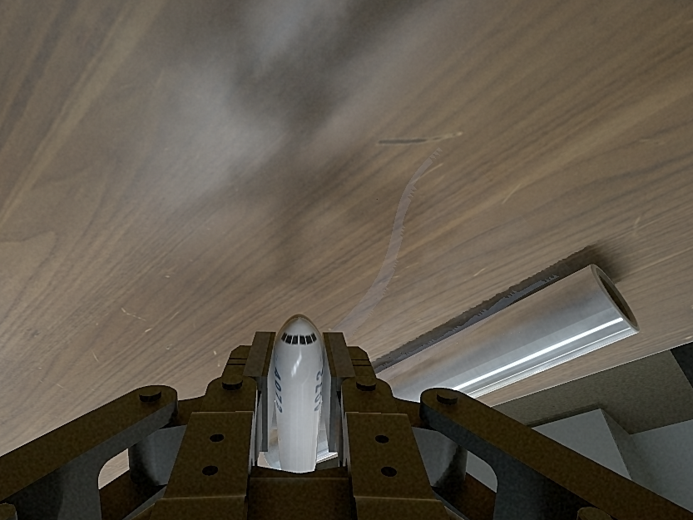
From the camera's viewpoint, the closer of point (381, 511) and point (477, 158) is point (381, 511).
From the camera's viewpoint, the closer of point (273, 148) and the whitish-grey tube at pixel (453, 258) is point (273, 148).
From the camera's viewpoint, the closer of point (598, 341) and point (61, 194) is point (61, 194).
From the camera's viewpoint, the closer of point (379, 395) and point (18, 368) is point (379, 395).
